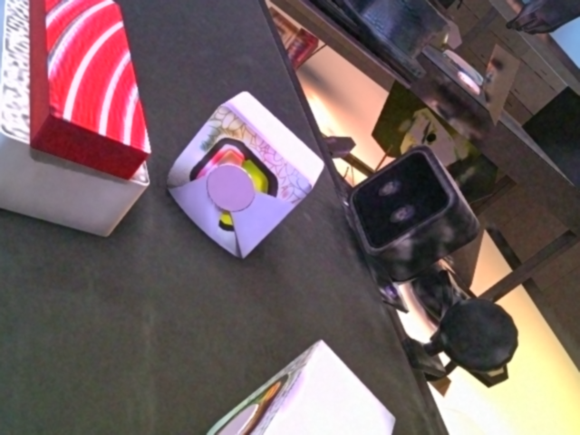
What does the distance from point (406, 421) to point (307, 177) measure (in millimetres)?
91

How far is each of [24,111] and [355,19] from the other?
1.895ft

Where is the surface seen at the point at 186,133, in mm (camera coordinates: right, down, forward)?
(-42, -34, 221)

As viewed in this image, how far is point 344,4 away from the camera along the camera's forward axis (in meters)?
0.649

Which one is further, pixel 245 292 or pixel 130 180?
pixel 245 292

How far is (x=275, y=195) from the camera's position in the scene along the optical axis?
169 millimetres

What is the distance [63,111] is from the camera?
118 millimetres

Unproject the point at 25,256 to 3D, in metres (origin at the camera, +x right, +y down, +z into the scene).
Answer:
(-0.061, 0.009, 0.127)

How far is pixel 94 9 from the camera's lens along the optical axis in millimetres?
163

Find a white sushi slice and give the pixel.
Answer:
(243, 170)

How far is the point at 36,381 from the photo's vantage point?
0.357 ft

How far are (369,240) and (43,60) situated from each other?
0.157 metres

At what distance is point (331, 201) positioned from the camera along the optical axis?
10.85 inches

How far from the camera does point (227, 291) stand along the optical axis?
169 mm

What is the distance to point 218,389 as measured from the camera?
0.458 ft

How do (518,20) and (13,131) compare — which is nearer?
(13,131)

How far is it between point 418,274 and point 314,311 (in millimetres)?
79

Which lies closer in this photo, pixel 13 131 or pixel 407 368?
pixel 13 131
